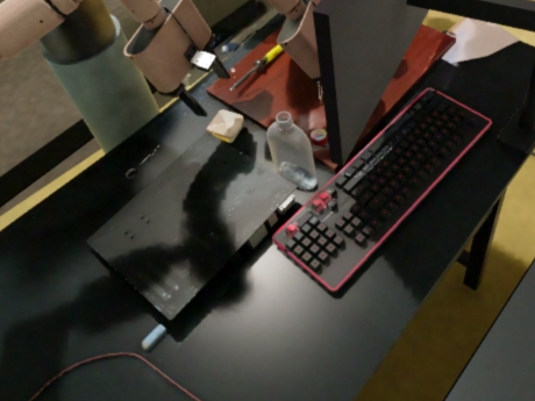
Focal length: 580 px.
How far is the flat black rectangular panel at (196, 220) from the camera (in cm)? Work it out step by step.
Physical span ≈ 29.6 cm
Edges: (129, 282), (259, 164)
Span in pixels = √((259 − 129)² + (282 − 164)²) = 176 px
Distance = focal length × physical span / span in pixels = 580 × 29.6 / 176 = 97.5 cm
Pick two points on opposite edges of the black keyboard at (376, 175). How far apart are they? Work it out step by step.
Physical span ≈ 14.7 cm
Edges: (355, 156), (413, 210)
Span in pixels = √((413 − 355)² + (210 − 156)²) = 79 px
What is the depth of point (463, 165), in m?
1.037
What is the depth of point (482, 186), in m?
1.004
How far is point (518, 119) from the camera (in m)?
1.074
